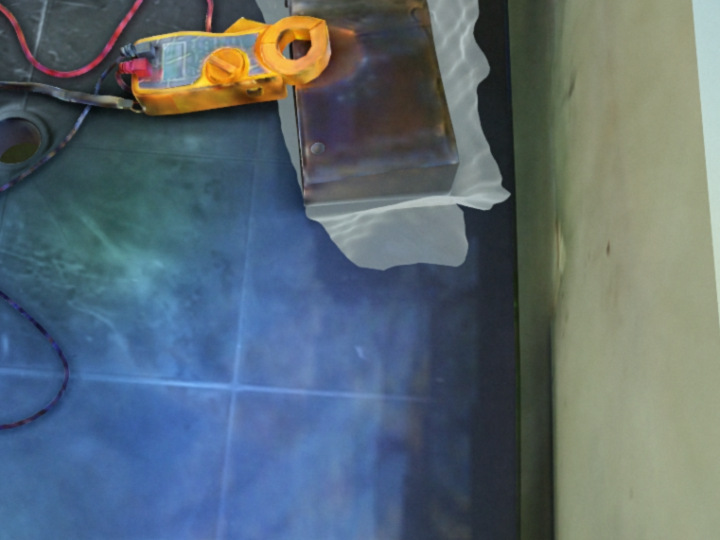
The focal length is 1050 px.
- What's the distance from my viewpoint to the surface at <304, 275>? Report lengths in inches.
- 30.3 in
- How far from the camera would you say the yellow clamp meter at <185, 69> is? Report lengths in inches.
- 31.2 in
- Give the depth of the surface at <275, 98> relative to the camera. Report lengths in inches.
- 31.5 in
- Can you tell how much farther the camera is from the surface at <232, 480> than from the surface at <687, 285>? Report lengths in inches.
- 8.0 in
